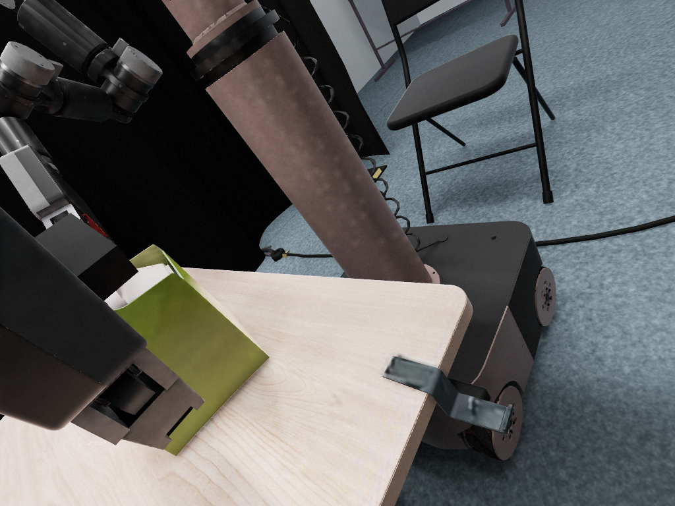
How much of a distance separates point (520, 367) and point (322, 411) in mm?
609

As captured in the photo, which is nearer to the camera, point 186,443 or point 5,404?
point 5,404

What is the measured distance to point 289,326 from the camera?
1.377 feet

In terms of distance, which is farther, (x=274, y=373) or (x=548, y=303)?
(x=548, y=303)

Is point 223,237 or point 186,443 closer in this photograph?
point 186,443

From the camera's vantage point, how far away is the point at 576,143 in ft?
4.461

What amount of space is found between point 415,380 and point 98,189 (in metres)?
1.727

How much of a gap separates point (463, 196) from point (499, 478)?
1.030 m

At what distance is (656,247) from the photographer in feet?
3.006

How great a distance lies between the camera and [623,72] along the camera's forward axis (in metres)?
1.522

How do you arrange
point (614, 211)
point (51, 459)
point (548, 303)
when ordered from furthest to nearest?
point (614, 211)
point (548, 303)
point (51, 459)

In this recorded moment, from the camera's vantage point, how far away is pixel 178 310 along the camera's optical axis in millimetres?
336

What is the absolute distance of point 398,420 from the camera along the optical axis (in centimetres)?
26.7

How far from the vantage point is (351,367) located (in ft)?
1.068

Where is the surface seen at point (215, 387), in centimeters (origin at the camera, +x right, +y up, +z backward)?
(-12.0, -13.3, -37.1)

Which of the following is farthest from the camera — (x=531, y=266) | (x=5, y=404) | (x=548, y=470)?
(x=531, y=266)

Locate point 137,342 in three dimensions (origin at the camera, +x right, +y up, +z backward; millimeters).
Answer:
(-77, -35, -144)

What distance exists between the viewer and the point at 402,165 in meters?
2.007

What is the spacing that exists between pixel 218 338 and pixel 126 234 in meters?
1.477

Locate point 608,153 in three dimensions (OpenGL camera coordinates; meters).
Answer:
(0.892, 0.326, -1.235)

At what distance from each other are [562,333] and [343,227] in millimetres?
605

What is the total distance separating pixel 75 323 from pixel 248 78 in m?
0.516

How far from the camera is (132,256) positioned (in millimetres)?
1666
